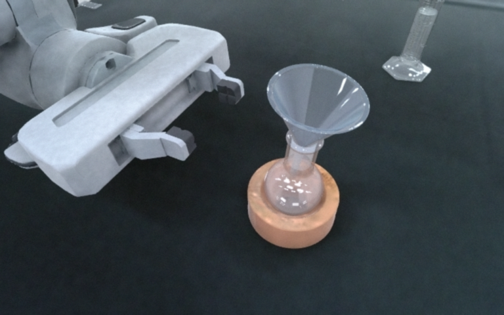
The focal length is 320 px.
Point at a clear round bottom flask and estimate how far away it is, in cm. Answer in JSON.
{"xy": [289, 180], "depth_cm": 25.2}
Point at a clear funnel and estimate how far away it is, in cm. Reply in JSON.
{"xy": [296, 98], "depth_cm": 22.7}
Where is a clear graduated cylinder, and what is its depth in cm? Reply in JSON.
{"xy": [432, 9], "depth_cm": 38.1}
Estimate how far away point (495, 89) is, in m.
0.422
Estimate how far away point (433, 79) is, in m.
0.441
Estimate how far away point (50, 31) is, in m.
0.293
